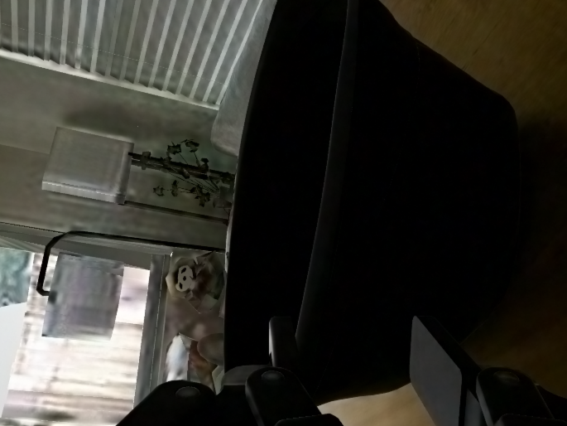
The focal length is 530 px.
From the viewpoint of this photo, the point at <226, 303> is 381 millimetres away.
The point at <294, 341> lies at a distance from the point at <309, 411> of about 38 millimetres.
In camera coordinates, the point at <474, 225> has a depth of 263 millimetres.
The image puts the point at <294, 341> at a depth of 143 millimetres.
